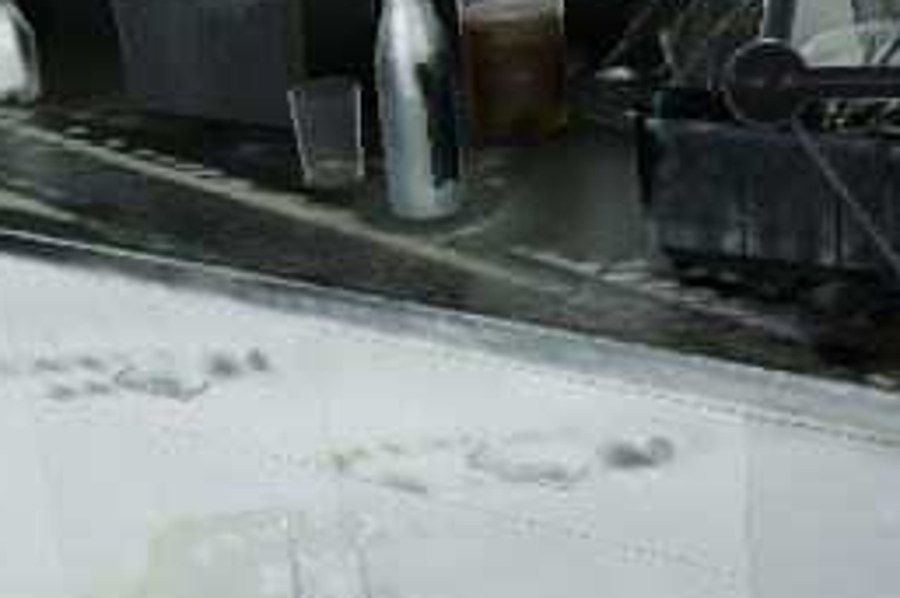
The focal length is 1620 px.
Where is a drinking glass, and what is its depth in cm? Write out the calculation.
Pixel: (327, 155)
Opposite edges: (320, 76), (341, 184)
Span in the image = √((341 - 320)² + (184 - 76)²) = 110 px
True span ≈ 11.6 cm
Distance from the camera = focal length · true span / span in the image = 1620 · 11.6 / 110 = 170.8 cm
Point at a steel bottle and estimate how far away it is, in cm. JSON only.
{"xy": [421, 131], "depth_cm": 148.0}
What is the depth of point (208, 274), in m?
1.468
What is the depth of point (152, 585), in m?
1.714
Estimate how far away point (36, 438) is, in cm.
173.1
